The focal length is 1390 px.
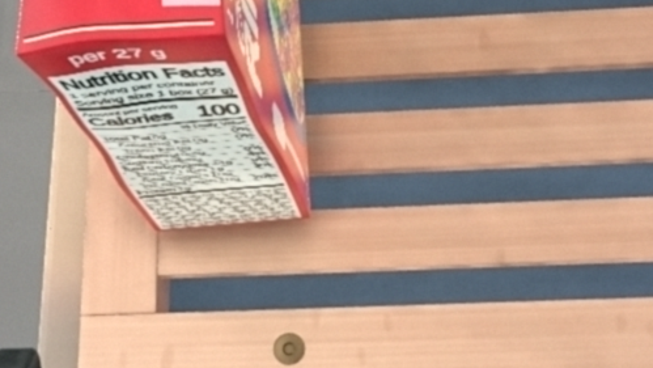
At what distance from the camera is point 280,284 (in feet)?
1.76

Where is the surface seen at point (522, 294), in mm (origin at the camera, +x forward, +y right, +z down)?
(525, 74, 41)

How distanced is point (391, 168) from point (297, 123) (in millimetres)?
31

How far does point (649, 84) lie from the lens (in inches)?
21.42

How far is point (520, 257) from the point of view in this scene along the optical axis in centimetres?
35.6

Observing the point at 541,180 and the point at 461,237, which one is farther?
the point at 541,180

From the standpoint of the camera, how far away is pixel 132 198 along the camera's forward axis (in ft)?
1.11

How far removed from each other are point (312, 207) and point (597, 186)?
110 millimetres

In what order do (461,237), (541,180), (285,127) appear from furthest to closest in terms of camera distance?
(541,180), (461,237), (285,127)

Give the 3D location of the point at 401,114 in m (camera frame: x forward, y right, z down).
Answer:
(0.371, 0.020, -0.019)

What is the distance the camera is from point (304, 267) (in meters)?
0.36

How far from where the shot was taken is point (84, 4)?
0.828 feet

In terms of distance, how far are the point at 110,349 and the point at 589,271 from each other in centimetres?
22.6

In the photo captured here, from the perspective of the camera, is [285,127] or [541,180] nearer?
[285,127]

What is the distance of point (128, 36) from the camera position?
250mm

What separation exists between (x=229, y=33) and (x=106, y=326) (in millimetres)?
132

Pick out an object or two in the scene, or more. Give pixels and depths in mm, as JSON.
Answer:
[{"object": "wooden slatted shelf", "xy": [263, 358], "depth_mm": 356}]

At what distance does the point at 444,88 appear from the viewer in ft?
1.81
